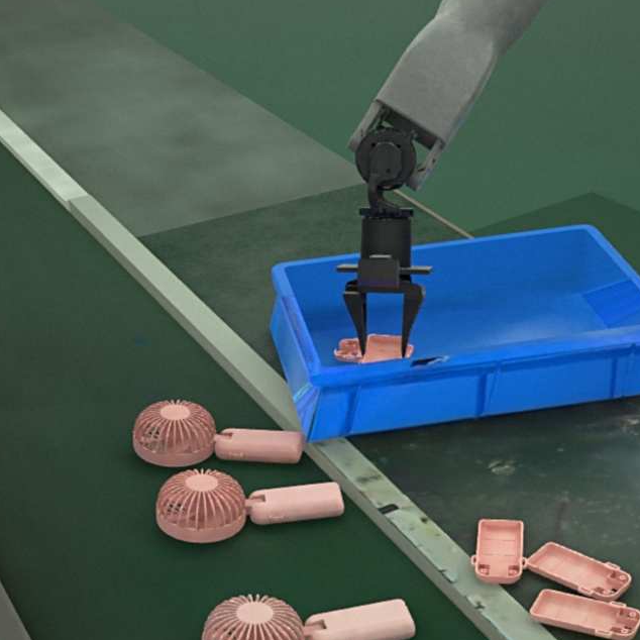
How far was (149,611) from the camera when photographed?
1378 mm

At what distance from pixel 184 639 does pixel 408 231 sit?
1.770 ft

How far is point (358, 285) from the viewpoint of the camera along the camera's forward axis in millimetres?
1584

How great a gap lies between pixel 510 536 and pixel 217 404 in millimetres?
437

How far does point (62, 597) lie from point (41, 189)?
1101 mm

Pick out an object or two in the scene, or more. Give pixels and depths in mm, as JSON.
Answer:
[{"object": "pink fan", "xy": [207, 513], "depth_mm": 1478}, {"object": "pink cover", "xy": [497, 550], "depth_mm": 1403}]

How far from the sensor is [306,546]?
145.4 cm

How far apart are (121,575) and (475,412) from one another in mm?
435

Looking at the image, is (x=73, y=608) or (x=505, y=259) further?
(x=505, y=259)

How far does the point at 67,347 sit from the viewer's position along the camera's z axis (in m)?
1.874

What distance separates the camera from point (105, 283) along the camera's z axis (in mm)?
2043

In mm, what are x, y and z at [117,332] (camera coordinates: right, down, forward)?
(-258, 16, 1904)

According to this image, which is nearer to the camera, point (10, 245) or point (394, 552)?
point (394, 552)

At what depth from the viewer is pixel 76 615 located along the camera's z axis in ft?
4.525

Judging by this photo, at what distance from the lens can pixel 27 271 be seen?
209.6cm

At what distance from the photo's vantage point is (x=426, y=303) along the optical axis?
1.887m

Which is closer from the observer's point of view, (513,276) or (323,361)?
(323,361)

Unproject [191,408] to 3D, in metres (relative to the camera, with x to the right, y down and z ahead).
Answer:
(-0.140, 0.096, 1.622)
